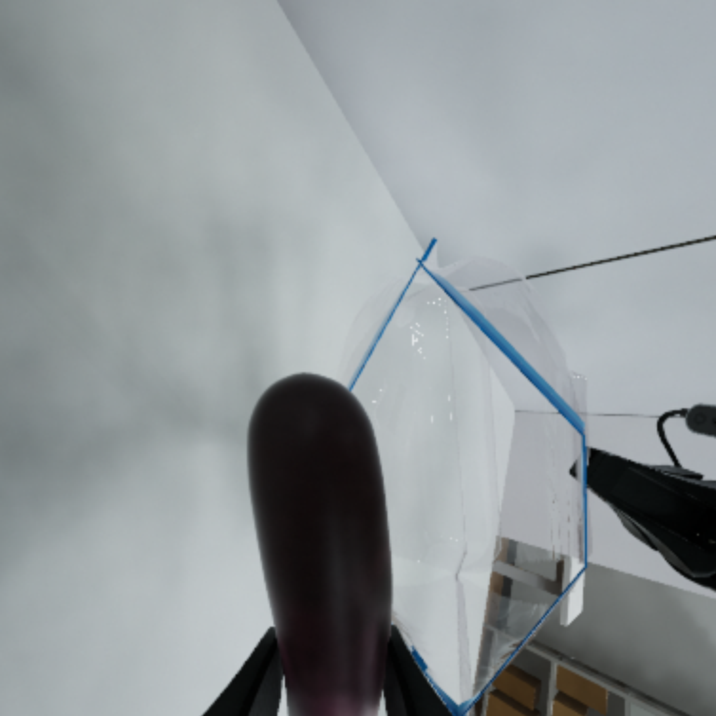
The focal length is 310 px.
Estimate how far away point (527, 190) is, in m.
0.28
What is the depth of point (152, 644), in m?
0.16
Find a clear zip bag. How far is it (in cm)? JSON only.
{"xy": [470, 376], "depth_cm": 33.2}
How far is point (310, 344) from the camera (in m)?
0.24
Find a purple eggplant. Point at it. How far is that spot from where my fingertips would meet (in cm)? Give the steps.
Where the fingertips would meet: pixel (332, 653), depth ≈ 11.8 cm
Purple eggplant: pixel (335, 471), depth ≈ 8.9 cm
Forward = object depth - fingertip depth = 8.9 - 11.8 = -2.9 cm
Right of the fingertips ≈ 0.2 cm
Down from the fingertips ≈ -7.7 cm
Total distance = sqrt(forward^2 + right^2 + down^2) = sqrt((-2.9)^2 + 0.2^2 + (-7.7)^2) = 8.2 cm
